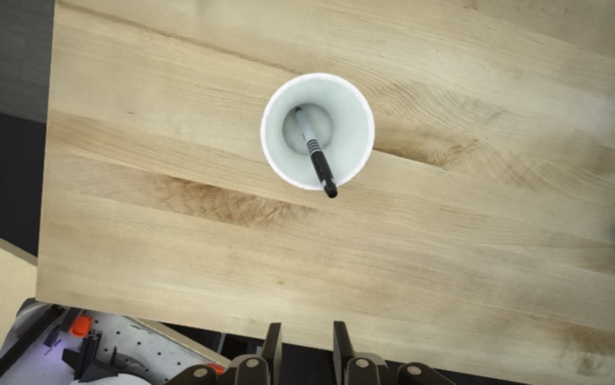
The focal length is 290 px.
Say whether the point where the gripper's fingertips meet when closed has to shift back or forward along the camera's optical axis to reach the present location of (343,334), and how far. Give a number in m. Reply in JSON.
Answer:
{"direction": "back", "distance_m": 0.018}

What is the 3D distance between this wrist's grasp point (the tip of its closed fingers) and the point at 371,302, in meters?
0.259

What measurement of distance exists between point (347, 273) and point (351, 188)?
0.377 feet

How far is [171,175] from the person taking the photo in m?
0.332

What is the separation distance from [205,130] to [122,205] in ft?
0.432

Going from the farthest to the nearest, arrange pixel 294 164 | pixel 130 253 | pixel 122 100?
pixel 130 253 > pixel 122 100 > pixel 294 164

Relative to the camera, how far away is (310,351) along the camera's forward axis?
1.475 m

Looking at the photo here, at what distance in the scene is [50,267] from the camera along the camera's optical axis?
34.7 cm

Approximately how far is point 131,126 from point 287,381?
1590 mm

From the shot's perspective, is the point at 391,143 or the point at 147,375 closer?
the point at 391,143

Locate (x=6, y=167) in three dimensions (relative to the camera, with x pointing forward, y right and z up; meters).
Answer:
(1.149, -1.184, 0.099)

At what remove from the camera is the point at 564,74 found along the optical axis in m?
0.339

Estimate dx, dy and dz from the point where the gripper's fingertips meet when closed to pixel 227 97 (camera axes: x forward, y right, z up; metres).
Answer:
(0.157, -0.086, 0.183)

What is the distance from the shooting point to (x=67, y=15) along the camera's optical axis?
0.286m

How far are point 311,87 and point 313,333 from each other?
320mm

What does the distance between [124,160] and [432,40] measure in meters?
0.363

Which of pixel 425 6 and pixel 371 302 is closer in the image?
pixel 425 6

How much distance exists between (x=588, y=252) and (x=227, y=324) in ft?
1.645

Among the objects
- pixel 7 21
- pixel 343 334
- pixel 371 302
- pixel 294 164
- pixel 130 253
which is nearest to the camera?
pixel 343 334

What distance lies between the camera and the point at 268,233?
35.8 centimetres

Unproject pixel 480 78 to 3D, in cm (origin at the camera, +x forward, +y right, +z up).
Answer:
(33.2, 19.7, 13.0)

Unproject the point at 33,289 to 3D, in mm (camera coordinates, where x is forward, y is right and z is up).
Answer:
(491, -462, -162)

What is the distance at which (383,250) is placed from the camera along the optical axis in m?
0.376

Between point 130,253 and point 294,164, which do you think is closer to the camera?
point 294,164

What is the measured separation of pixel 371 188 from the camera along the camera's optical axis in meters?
0.355

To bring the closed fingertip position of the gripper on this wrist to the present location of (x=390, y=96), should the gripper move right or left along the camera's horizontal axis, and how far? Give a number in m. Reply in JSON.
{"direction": "right", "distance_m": 0.094}

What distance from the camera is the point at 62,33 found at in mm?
290
